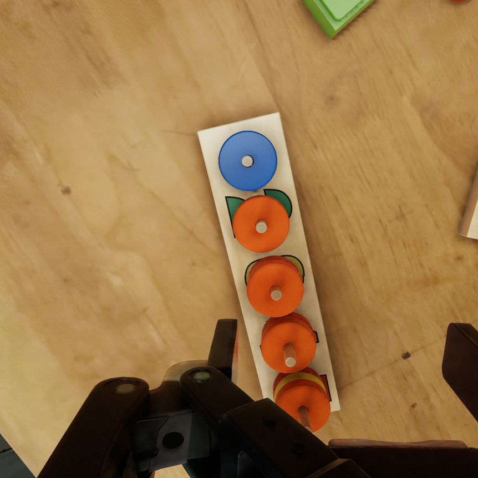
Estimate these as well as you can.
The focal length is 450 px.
<question>How much jaw opening does the blue ring at column 249, row 140 require? (Unit: cm)</question>
<answer>4 cm</answer>
